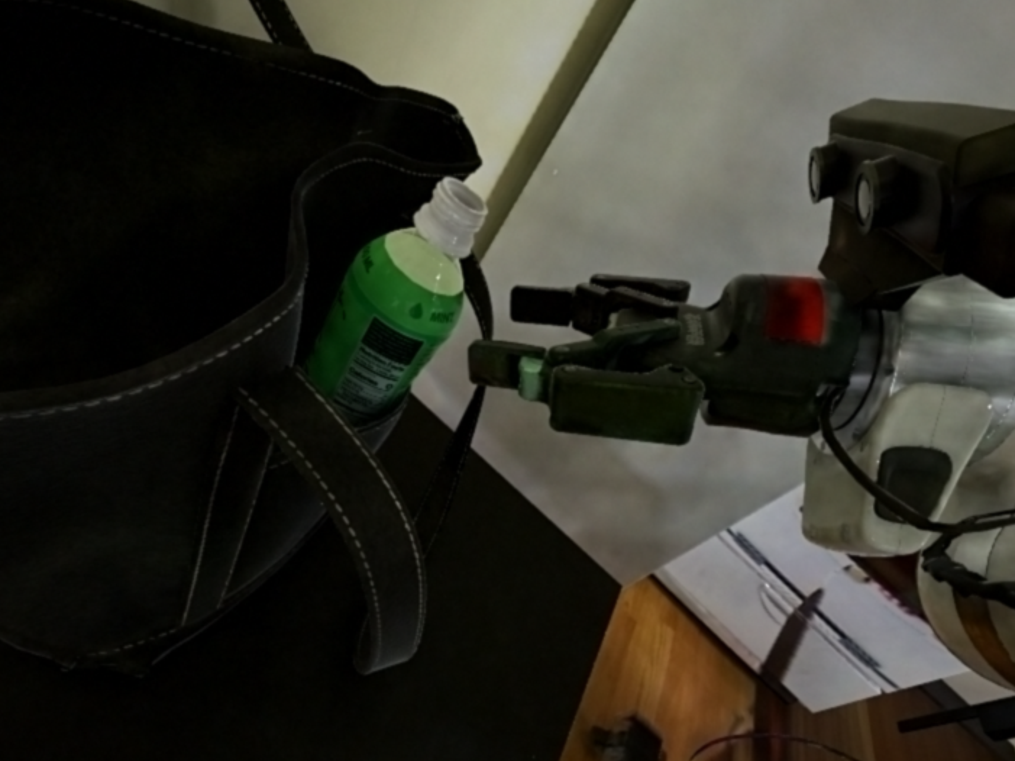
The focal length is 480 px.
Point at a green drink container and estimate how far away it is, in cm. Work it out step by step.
Location: (380, 300)
Edges: (353, 262), (449, 337)
Size in pixels = sqrt((449 - 353)^2 + (337 - 262)^2) = 122 px
True size ≈ 6.3 cm
Distance from the camera = focal length * true size / size in pixels = 480 * 6.3 / 122 = 24.8 cm
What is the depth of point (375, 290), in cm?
24.2
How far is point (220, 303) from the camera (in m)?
0.387
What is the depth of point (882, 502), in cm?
16.1
